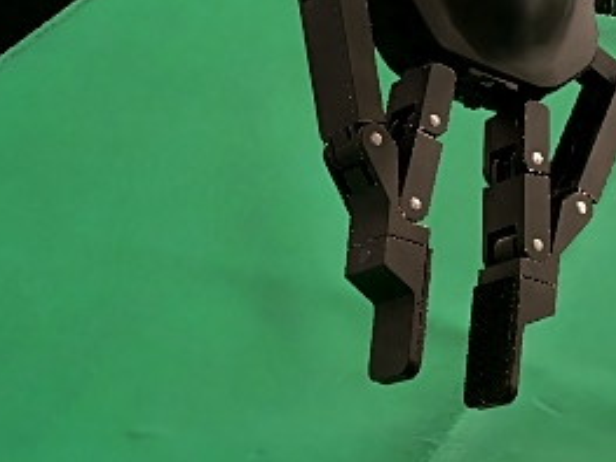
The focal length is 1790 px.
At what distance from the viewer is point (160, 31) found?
99.2 cm

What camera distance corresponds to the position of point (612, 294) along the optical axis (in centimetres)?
77.8

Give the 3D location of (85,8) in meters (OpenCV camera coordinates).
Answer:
(-0.125, -0.125, 1.019)

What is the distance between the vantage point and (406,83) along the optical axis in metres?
0.536

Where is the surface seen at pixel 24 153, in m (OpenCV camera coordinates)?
(-0.140, -0.038, 0.894)

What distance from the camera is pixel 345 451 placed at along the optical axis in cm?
70.2

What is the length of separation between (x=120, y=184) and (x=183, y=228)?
0.051 metres

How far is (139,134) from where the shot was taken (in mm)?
904

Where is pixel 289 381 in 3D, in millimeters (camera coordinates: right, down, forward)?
(-8, 62, 739)

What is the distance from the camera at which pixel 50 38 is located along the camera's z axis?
991mm

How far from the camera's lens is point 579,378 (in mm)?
732

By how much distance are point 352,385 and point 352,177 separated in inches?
9.09

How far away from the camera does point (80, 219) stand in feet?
2.770

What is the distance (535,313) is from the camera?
0.528 m
